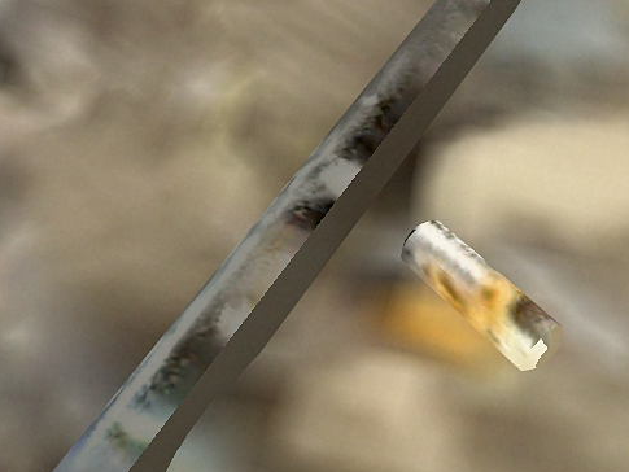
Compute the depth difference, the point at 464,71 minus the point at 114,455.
0.045m.
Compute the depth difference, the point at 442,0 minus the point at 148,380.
0.043m.
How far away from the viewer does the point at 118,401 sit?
0.143m.
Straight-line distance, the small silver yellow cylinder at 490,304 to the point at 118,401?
0.073m.
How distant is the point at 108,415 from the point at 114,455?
0.008m.
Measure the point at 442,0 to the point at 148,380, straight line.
0.114m.
